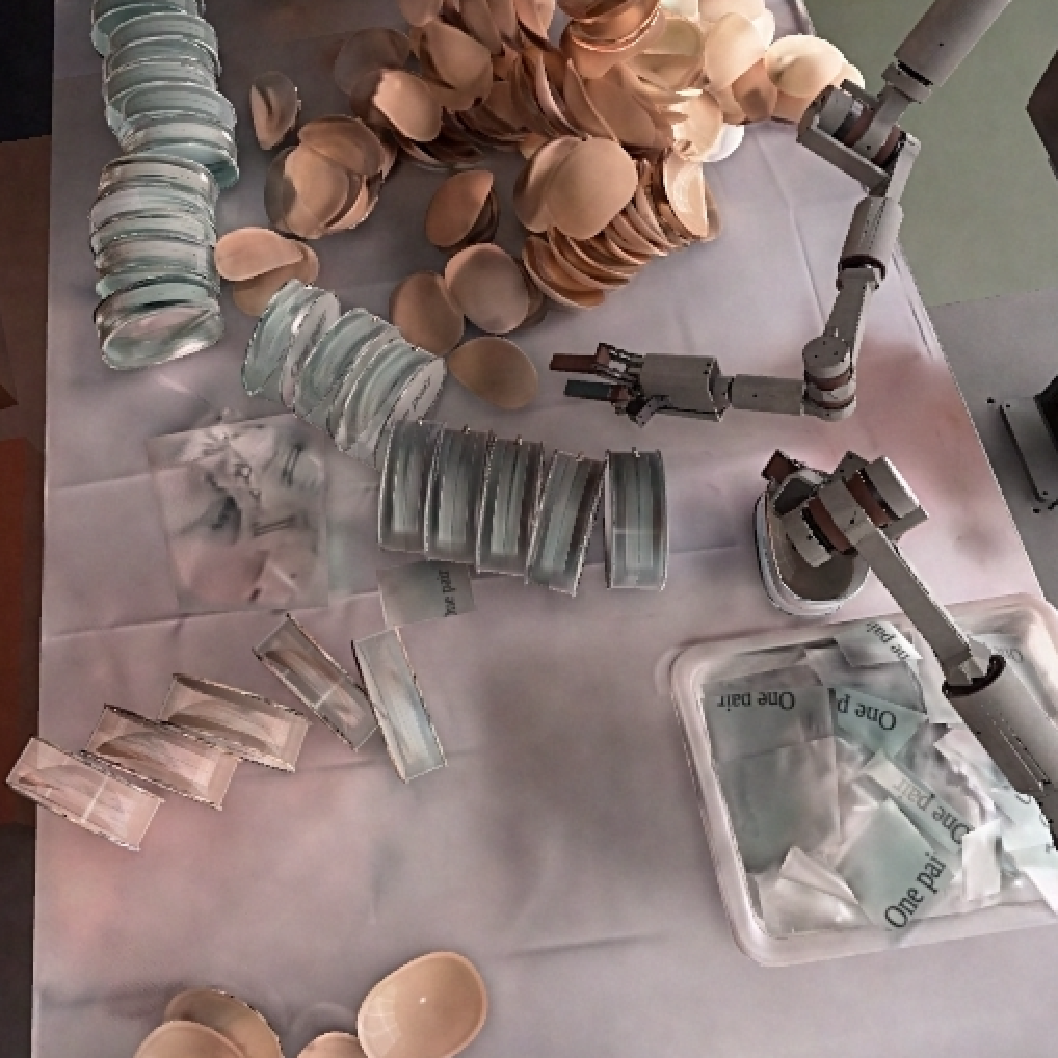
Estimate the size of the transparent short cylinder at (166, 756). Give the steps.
Actual size ≈ 15.5 cm
Endpoints: (96, 729), (230, 782)
Size in the image = sqrt((230 - 96)^2 + (782 - 729)^2) = 144 px
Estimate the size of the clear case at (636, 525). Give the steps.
Actual size ≈ 15.5 cm
Endpoints: (636, 451), (636, 587)
Size in the image = 587 - 451 = 136 px
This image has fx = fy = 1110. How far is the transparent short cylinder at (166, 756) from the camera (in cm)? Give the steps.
Distance = focal length * actual size / size in the image = 1110 * 15.5 / 144 = 119.5 cm
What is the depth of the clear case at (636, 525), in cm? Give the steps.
Distance = focal length * actual size / size in the image = 1110 * 15.5 / 136 = 126.5 cm
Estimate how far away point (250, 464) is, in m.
1.381
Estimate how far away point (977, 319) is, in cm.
181.7
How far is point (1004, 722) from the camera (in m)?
0.835
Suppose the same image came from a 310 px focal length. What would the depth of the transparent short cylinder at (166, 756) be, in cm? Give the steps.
Distance = focal length * actual size / size in the image = 310 * 15.5 / 144 = 33.4 cm
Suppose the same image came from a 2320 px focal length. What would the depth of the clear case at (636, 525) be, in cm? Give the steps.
Distance = focal length * actual size / size in the image = 2320 * 15.5 / 136 = 264.4 cm
